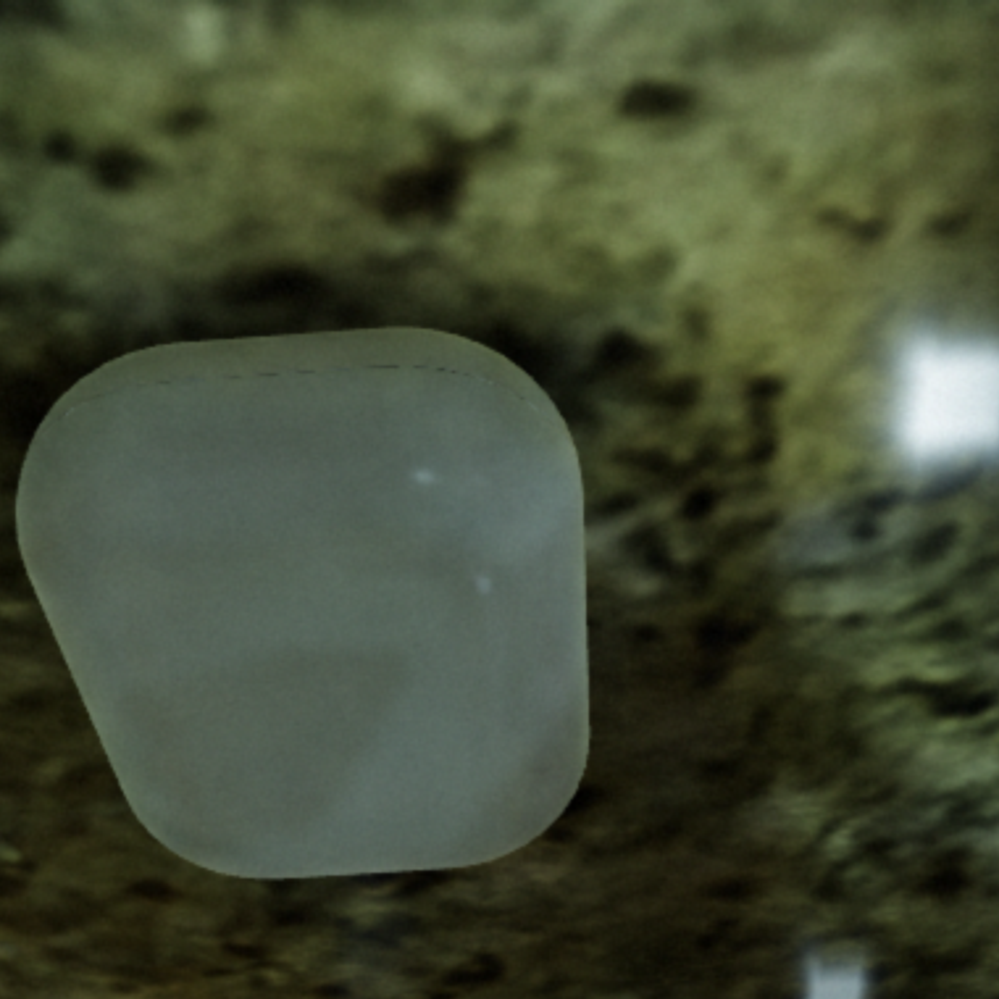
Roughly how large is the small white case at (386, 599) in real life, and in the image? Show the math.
Real span ≈ 4.1 cm
Opposite edges: (49, 621), (585, 587)
Span in pixels = √((585 − 49)² + (621 − 587)²) = 537 px
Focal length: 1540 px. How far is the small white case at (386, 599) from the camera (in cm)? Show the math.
Distance from the camera = focal length × real span ÷ span in pixels = 1540 × 4.1 ÷ 537 = 11.8 cm
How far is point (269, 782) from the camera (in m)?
0.132
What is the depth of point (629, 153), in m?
0.112
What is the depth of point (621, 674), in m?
0.158
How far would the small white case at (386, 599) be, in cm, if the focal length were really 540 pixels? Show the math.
Distance from the camera = focal length × real span ÷ span in pixels = 540 × 4.1 ÷ 537 = 4.1 cm
